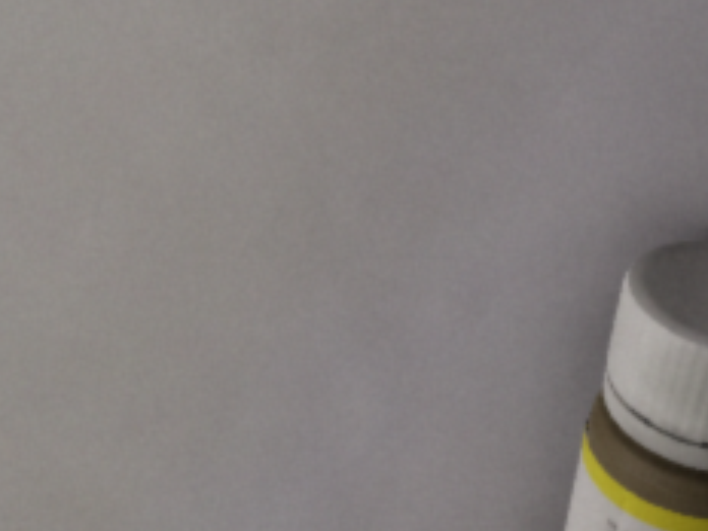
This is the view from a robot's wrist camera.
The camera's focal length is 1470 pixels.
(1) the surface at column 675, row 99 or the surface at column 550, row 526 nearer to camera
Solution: The surface at column 675, row 99.
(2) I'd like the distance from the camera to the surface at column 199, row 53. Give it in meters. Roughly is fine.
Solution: Roughly 0.14 meters.
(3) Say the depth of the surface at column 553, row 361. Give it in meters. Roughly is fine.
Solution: Roughly 0.16 meters.
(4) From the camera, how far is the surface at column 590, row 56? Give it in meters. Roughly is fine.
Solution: Roughly 0.14 meters.
